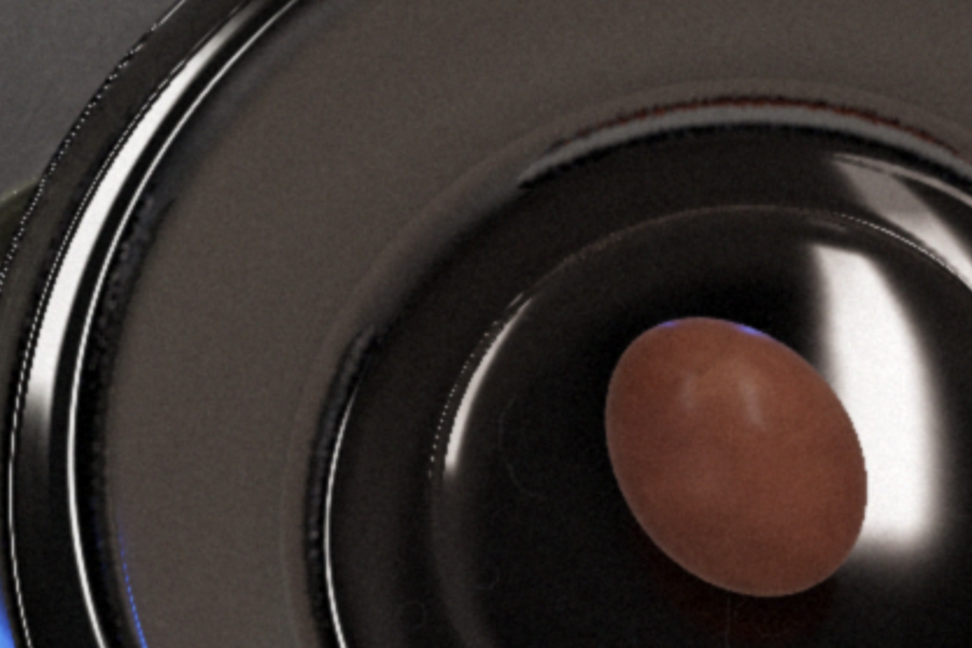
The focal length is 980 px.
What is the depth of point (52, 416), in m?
0.144
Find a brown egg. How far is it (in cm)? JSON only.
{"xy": [747, 413], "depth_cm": 15.1}
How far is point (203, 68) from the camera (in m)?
0.181
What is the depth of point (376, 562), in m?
0.201
